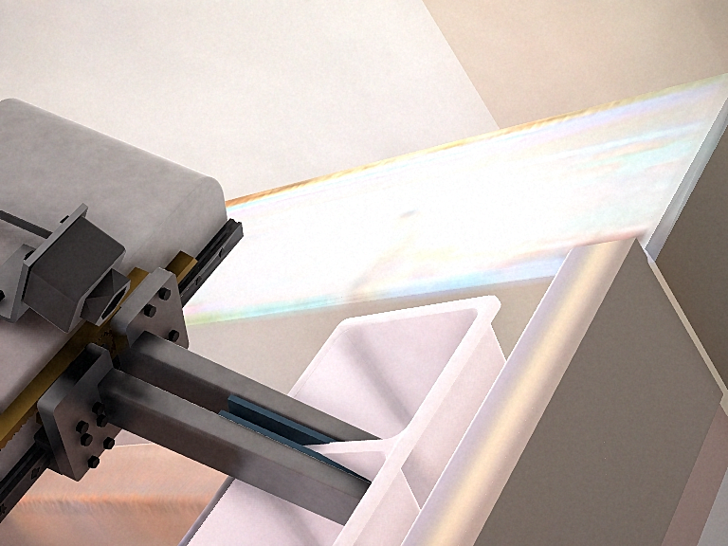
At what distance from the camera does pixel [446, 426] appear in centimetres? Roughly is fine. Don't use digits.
thirty-five centimetres
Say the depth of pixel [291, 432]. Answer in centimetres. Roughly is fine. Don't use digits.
thirty-six centimetres
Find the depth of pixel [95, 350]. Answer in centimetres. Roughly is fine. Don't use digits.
thirty-seven centimetres
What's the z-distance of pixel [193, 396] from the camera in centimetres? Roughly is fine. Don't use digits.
thirty-eight centimetres
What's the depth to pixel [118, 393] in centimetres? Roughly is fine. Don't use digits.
thirty-seven centimetres
